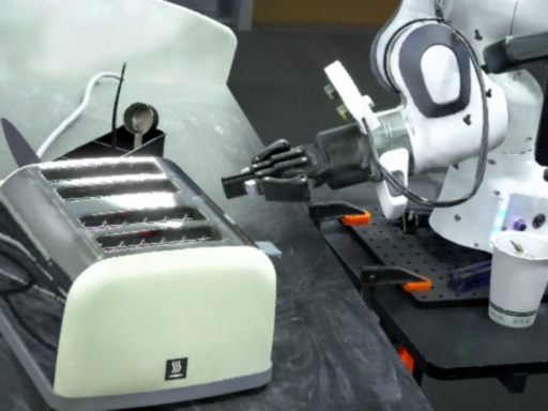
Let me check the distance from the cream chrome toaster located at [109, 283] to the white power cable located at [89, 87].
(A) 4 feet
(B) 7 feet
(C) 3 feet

(C)

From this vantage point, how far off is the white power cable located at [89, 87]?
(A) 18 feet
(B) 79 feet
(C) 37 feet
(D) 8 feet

(D)

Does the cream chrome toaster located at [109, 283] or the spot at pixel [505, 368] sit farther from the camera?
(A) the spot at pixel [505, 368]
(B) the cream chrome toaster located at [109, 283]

(A)

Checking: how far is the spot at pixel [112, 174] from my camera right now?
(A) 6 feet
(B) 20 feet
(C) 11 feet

(A)

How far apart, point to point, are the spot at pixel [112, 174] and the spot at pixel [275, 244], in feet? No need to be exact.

1 foot.

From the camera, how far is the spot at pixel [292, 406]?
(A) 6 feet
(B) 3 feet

(A)

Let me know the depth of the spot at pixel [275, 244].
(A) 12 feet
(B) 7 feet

(B)

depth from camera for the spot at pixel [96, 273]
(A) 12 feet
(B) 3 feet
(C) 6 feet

(C)

